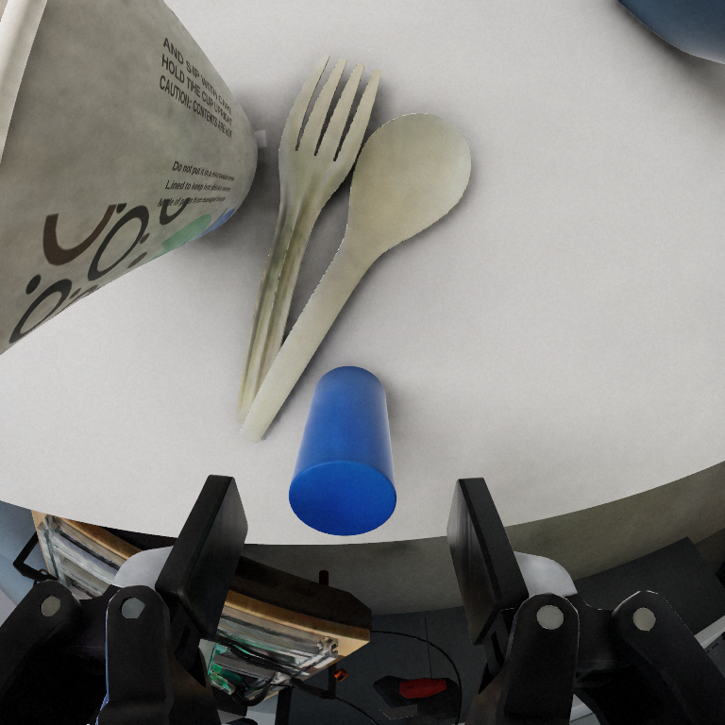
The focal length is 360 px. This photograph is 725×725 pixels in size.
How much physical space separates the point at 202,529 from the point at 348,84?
129 mm

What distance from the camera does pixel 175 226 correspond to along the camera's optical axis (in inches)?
2.63

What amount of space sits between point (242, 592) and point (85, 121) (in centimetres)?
60.9

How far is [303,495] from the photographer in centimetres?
9.2

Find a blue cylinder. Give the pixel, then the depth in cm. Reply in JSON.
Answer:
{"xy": [354, 490], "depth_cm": 9.1}

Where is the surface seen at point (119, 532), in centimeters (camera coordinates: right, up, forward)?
(-37.7, -26.4, 42.8)

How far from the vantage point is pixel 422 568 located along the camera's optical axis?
1.526m

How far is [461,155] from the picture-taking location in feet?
0.334

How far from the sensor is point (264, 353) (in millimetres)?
136

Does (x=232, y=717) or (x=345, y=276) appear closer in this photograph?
(x=345, y=276)

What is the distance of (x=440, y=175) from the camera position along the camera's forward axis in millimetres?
109

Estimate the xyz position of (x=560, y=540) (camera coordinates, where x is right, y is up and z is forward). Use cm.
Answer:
(100.5, -90.4, 149.0)

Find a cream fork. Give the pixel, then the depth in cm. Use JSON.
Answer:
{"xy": [304, 194], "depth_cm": 11.0}

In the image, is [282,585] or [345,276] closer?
[345,276]

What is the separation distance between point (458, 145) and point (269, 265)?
3.02 inches

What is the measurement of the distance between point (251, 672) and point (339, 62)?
2.679 feet

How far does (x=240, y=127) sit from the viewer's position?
80 millimetres

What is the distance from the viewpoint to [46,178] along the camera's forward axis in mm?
22

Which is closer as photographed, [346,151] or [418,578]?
[346,151]
